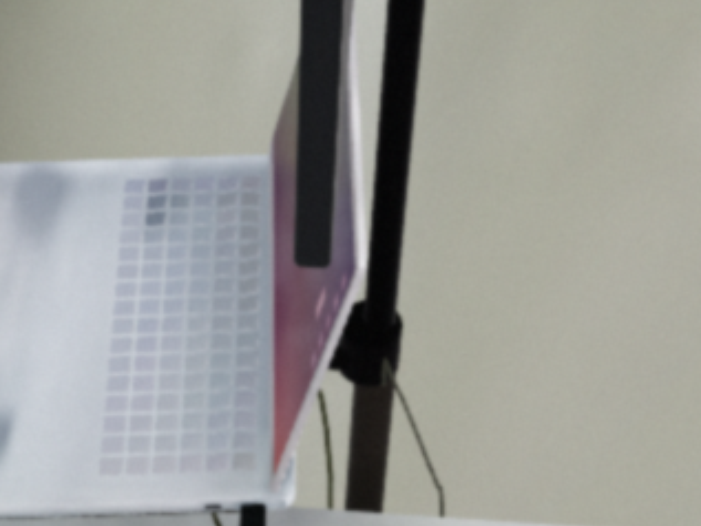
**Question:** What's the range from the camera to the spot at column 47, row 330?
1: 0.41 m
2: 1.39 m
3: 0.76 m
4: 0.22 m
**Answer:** 2

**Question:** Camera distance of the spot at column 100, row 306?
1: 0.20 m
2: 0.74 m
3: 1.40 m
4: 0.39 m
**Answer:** 3

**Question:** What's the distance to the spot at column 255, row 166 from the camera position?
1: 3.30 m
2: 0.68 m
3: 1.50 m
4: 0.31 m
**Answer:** 3

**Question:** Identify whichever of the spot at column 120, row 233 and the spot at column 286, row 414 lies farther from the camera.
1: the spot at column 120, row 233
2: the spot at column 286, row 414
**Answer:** 1

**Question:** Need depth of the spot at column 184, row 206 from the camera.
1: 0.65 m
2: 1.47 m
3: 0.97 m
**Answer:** 2

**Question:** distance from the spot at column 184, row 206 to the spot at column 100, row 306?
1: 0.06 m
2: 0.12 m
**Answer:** 2

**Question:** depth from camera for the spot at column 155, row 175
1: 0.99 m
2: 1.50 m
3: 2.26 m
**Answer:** 2

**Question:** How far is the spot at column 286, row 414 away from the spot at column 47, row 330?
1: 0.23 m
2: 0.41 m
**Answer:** 1

